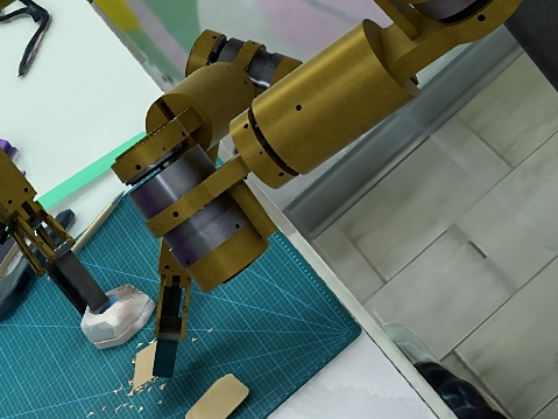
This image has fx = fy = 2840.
the point at (x=241, y=78) z-depth = 8.9 feet
the point at (x=296, y=148) camera range = 8.1 feet
the point at (x=397, y=411) compared to the point at (x=35, y=375), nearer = the point at (x=397, y=411)
deeper object, the point at (x=7, y=74) vs the point at (x=267, y=382) = the point at (x=7, y=74)
lens-to-point at (x=61, y=53) distance = 12.6 feet
line length the point at (x=35, y=375) to the point at (x=241, y=78) = 2.2 feet
